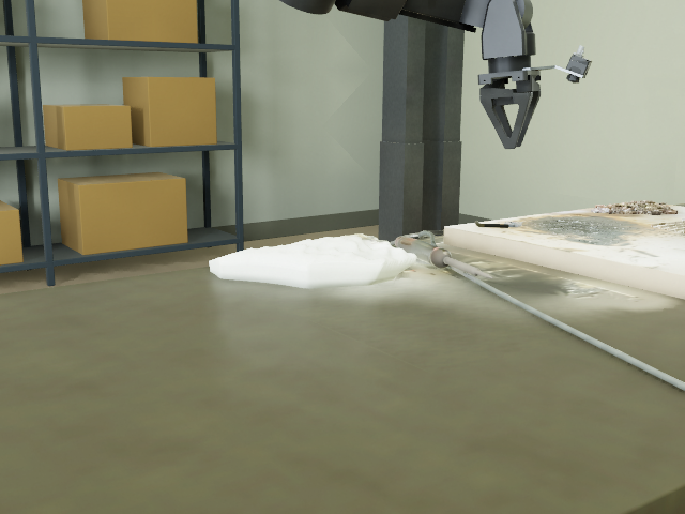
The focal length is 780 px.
- Roughly how far is the spot at (599, 406) from the pale grey cable at (645, 367) in the actual scene (cm)? A rough figure will do. Write numbers in words.
- nine centimetres
- Roughly how far is the spot at (633, 457) from the spot at (75, 454) in the actual scene (cm)? A rough figure will do. Write numbers in words.
- thirty-three centimetres
- Roughly how far is the spot at (171, 319) from the spot at (406, 129) in the actual scene (cm)? A rough figure will do. Write numbers in words.
- seventy-nine centimetres
- Roughly how far is the spot at (20, 302) from the spot at (551, 510) in the actual scene (cm)? A rough figure will do. Write numbers in words.
- fifty-eight centimetres
- Which is farther away in this picture, the spot at (406, 129) or the pale grey cable at (645, 367)?
- the spot at (406, 129)
- Estimate how far from the lens the spot at (75, 454) is. [cm] A rough figure will do. Write numbers in words.
- forty-six centimetres
